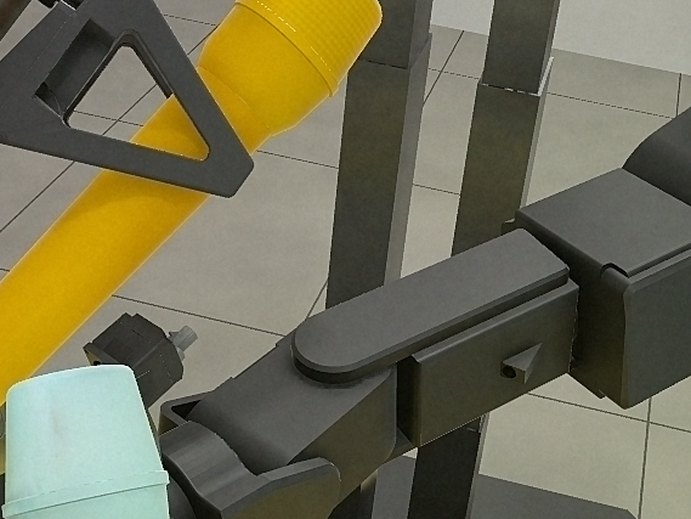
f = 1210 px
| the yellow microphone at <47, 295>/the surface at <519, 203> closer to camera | The yellow microphone at <47, 295> |
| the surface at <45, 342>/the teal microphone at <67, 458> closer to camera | The teal microphone at <67, 458> |
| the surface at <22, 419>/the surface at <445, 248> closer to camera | The surface at <22, 419> |
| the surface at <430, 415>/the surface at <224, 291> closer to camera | The surface at <430, 415> |
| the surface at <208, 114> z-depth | 40 centimetres |
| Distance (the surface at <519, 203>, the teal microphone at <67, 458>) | 60 centimetres |
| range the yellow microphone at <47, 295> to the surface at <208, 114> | 8 centimetres |
